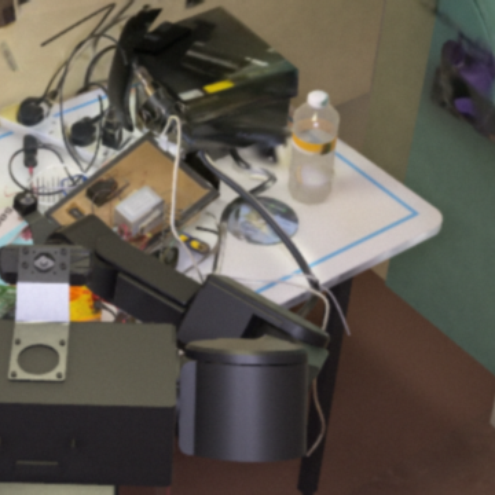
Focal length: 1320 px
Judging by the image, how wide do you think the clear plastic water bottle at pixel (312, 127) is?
0.07 m
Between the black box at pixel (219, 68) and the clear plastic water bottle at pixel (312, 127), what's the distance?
0.22 m
